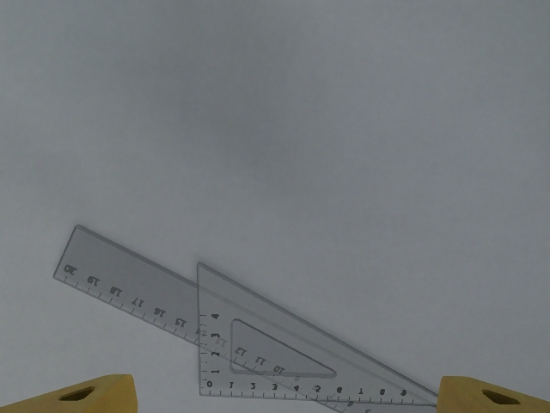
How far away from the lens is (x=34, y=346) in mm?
157

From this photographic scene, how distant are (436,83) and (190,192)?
0.097 metres

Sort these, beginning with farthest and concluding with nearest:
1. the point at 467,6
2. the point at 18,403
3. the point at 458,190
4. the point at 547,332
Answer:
the point at 547,332
the point at 458,190
the point at 467,6
the point at 18,403

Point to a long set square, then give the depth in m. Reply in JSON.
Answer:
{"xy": [223, 291], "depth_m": 0.142}

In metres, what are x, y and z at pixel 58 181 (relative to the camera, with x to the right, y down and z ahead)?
(-0.082, -0.010, 0.131)

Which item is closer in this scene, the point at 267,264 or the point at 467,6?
the point at 467,6

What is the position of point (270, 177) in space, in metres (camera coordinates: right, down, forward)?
(-0.002, -0.011, 0.130)

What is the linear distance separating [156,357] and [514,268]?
16.1 cm

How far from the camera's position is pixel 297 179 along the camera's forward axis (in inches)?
5.13

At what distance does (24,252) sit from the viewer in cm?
14.1

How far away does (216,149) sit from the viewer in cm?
12.6

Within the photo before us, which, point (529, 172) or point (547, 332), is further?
point (547, 332)

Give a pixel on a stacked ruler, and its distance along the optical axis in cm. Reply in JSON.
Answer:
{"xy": [174, 296], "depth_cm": 14.5}

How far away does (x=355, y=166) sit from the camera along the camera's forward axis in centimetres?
12.8

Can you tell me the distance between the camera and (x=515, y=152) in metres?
0.127

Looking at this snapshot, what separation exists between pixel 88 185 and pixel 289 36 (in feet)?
0.300

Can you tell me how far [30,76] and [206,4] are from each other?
2.58 inches

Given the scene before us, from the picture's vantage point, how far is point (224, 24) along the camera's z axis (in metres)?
0.113

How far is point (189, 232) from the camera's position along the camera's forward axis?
13.8 centimetres
